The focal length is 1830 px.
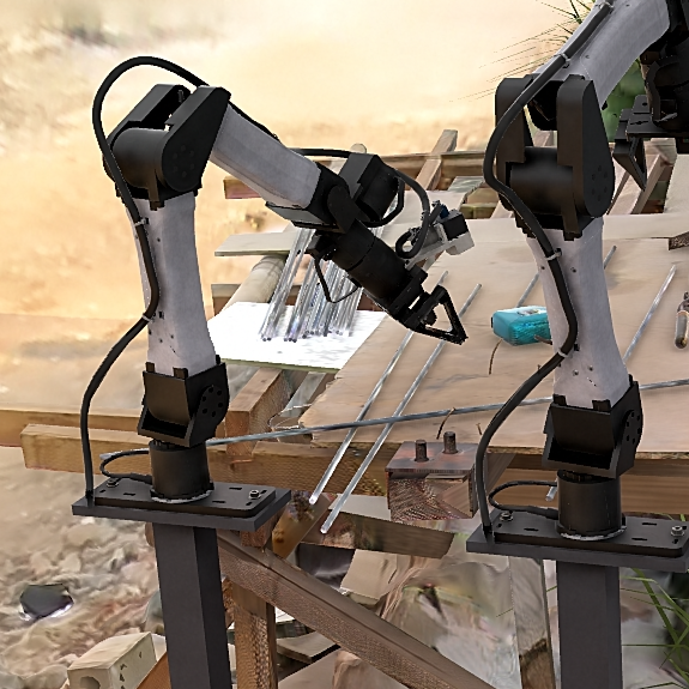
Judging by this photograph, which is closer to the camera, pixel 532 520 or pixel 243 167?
pixel 532 520

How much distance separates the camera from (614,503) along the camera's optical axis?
1791mm

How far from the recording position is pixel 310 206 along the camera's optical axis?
80.62 inches

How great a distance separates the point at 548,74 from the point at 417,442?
0.559 metres

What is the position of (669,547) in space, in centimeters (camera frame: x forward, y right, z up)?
(175.9, 31.3, -19.5)

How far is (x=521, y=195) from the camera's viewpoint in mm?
1677

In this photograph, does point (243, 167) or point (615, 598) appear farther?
point (243, 167)

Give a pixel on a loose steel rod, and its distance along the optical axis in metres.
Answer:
(344,424), 2.187 metres

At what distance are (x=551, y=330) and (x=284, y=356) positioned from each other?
840 millimetres

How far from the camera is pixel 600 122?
1.651 metres

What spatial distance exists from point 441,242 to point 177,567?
1.636ft

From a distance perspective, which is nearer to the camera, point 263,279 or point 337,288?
point 337,288

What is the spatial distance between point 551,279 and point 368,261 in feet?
1.485

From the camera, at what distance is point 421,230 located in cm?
214.3

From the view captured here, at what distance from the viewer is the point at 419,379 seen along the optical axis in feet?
7.732

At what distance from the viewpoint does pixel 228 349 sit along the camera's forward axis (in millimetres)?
2575

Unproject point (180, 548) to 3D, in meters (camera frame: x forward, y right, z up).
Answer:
(2.003, -0.180, -0.223)

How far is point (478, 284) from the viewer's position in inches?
109.69

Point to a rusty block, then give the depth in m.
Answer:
(458, 455), 2.077 m
